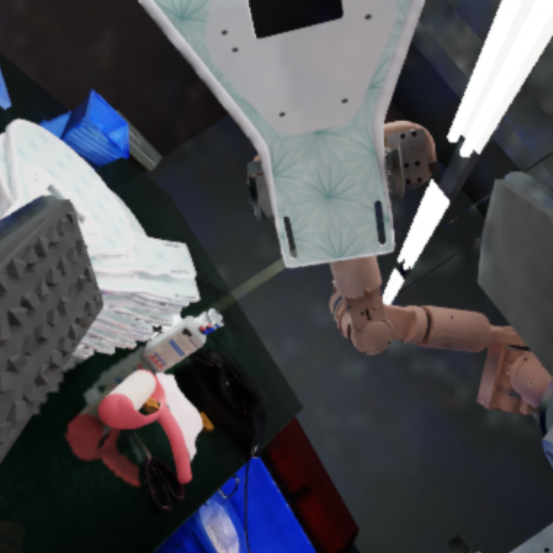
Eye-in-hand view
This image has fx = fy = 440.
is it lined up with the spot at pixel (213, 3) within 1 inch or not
No.
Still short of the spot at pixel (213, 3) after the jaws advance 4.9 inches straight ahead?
Yes.
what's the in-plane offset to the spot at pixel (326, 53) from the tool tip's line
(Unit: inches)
right: 0.9, up: 1.2
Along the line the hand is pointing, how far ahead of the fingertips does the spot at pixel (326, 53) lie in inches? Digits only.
7.0
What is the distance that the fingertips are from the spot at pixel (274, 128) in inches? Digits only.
6.9
